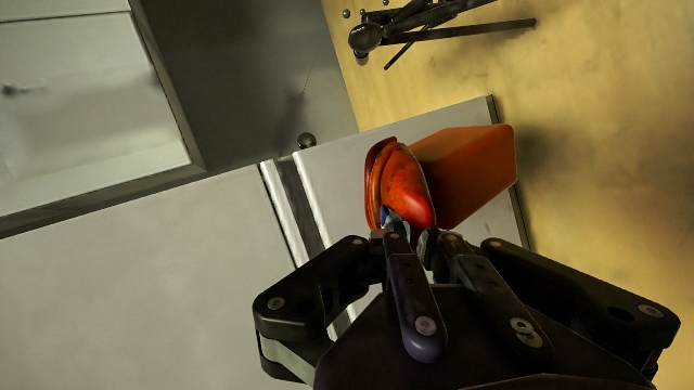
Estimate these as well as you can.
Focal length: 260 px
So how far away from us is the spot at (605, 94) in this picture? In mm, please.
Approximately 279 mm.
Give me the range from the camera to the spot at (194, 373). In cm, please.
Approximately 23.5 cm.
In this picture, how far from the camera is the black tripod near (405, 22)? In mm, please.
Approximately 230 mm.
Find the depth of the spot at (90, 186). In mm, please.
Approximately 604 mm.
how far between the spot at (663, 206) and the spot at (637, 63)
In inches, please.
Approximately 5.7 in.
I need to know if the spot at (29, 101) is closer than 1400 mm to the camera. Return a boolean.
True
